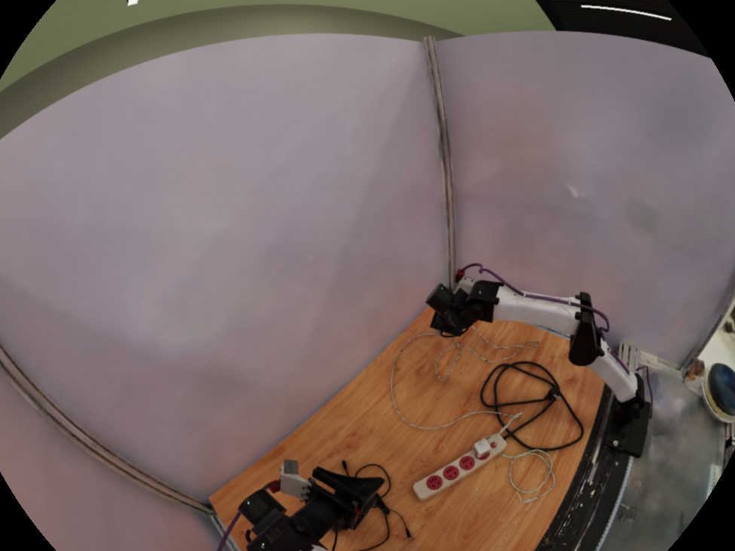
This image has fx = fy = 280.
| viewer distance to the point at (602, 392) | 23.6in |
| camera range to the white power strip near (448, 475) | 20.6in |
| the point at (449, 352) z distance from camera | 34.1in |
